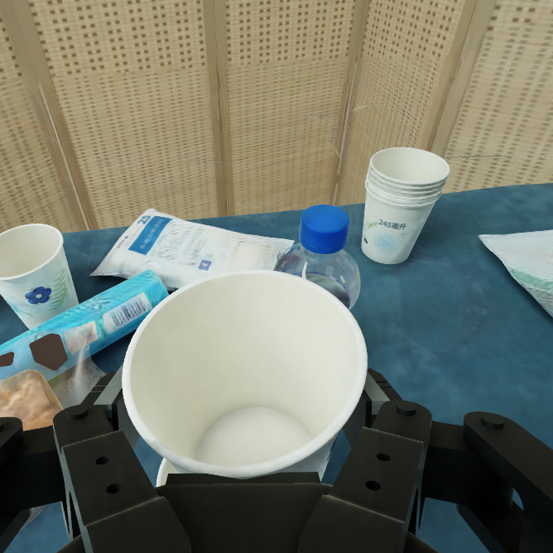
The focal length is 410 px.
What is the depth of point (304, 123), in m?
1.452
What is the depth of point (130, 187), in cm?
131.9
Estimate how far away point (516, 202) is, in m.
0.531
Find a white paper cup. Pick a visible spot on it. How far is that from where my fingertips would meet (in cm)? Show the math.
Where the fingertips would meet: at (240, 381), depth ≈ 15.0 cm
White paper cup: at (267, 340), depth ≈ 16.7 cm
Forward = object depth - fingertip depth = 16.7 - 15.0 = 1.7 cm
Right of the fingertips ≈ 1.1 cm
Down from the fingertips ≈ -1.2 cm
Total distance = √(forward² + right² + down²) = √(1.7² + 1.1² + (-1.2)²) = 2.4 cm
